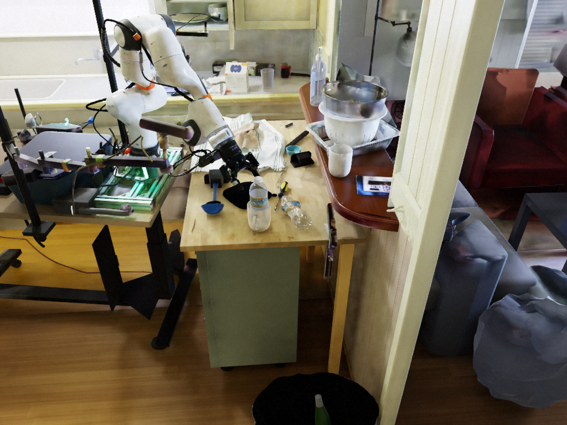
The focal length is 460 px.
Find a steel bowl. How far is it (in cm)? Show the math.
Pixel: (352, 107)
Edges: (322, 100), (385, 100)
Span in the image = 385 − 322 = 63 px
Physical span ≈ 23.1 cm
Distance from the camera = focal length × physical span / span in the image = 460 × 23.1 / 63 = 168.7 cm
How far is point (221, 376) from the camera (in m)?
2.227
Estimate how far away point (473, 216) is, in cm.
254.6
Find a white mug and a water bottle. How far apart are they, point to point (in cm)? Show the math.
White mug: at (344, 157), depth ≈ 161.0 cm
Water bottle: at (256, 201), depth ≈ 158.3 cm
Offset in the image plane ≈ 34.3 cm
Depth offset = 161.0 − 158.3 = 2.7 cm
Distance = √(offset in the image plane² + depth offset²) = √(34.3² + 2.7²) = 34.4 cm
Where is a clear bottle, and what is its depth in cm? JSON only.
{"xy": [297, 216], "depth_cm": 164.8}
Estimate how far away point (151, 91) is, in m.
1.834
